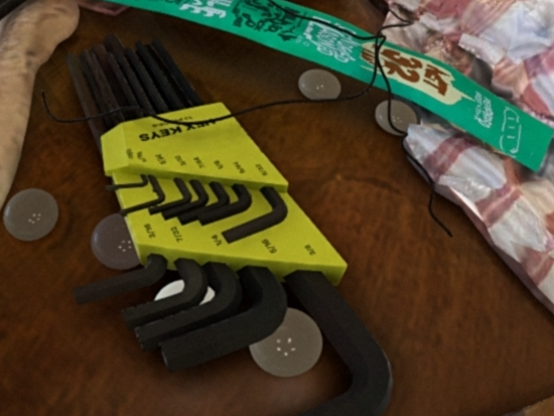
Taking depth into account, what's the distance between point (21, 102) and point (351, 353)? roughly 138 mm
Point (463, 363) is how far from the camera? roughly 119 mm
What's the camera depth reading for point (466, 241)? roughly 148 mm
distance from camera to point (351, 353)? roughly 100 mm
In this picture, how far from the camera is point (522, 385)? roughly 116 mm
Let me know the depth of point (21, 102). roughly 134 mm
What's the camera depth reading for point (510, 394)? roughly 114 mm
